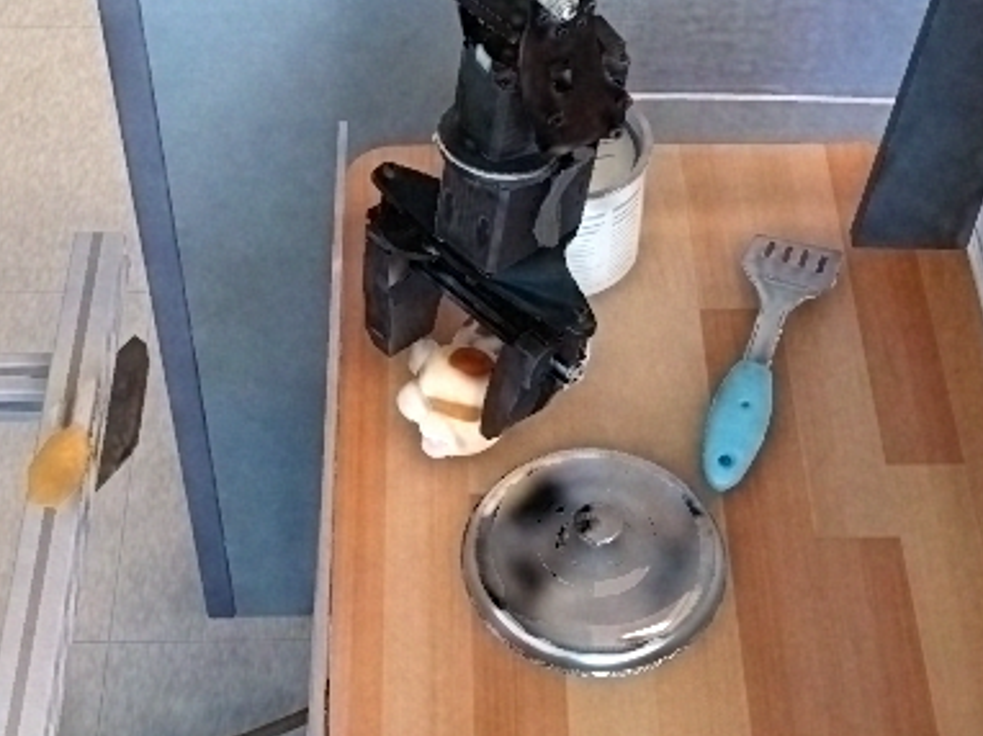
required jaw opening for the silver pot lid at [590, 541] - 9.0 centimetres
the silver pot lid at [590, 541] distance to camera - 58.8 centimetres
